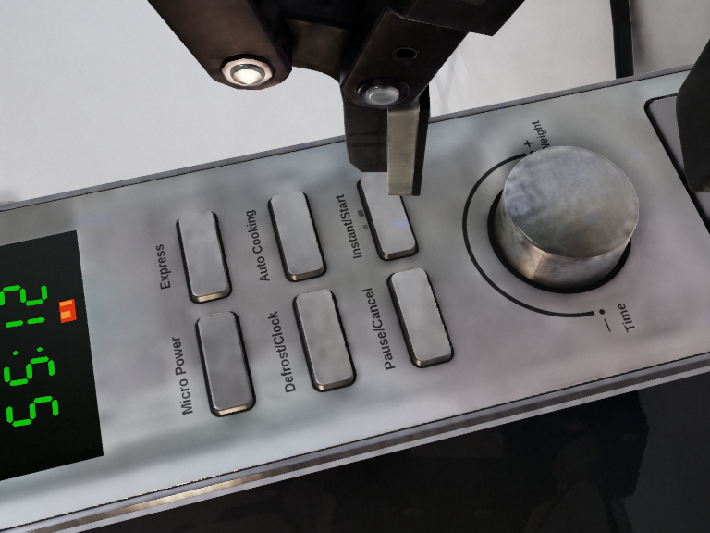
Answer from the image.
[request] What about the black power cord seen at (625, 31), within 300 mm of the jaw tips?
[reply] yep
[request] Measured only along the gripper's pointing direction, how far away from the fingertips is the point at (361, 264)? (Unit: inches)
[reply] Approximately 1.2 in.
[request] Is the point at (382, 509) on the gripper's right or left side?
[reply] From what I can see, left.
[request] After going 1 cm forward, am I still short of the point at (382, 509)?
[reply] yep
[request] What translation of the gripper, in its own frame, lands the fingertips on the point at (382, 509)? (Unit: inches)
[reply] The hand-frame displacement from the fingertips to the point at (382, 509) is 1.3 in to the left, 2.6 in down and 0.8 in forward.
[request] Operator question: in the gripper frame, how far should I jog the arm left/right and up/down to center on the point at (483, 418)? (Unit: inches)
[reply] Go 0.5 in to the left and 1.9 in down.
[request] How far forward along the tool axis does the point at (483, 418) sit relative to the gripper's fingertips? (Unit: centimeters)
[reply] I'd say 2.8 cm.
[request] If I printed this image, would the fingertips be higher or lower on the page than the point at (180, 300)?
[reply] In the image, the fingertips appear higher than the point at (180, 300).
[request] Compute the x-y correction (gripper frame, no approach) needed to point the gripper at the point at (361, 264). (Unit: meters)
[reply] The sideways and vertical offset from the gripper's axis to the point at (361, 264) is 0.037 m to the left and 0.012 m down.
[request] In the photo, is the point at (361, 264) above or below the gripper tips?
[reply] The point at (361, 264) appears below the gripper tips in the photo.
